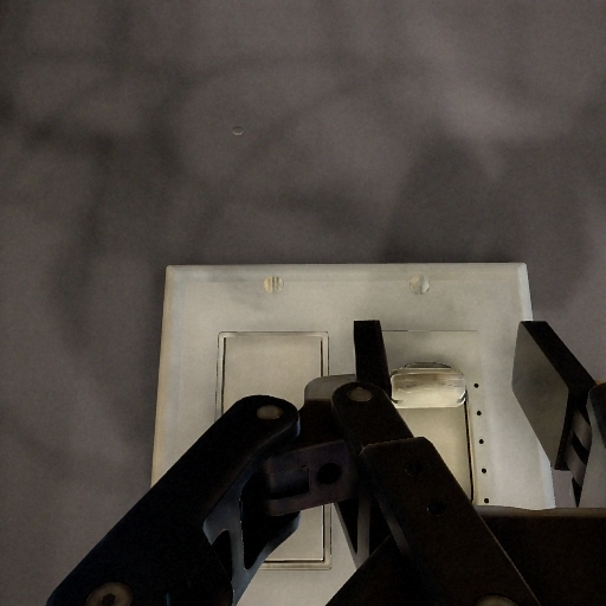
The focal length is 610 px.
| estimated depth of the slider switch at (x=405, y=387) | 0.17 m |
| direct distance the spot at (x=104, y=532)–the slider switch at (x=405, y=387) | 0.10 m |
| distance from camera to the spot at (x=104, y=532) | 0.18 m |
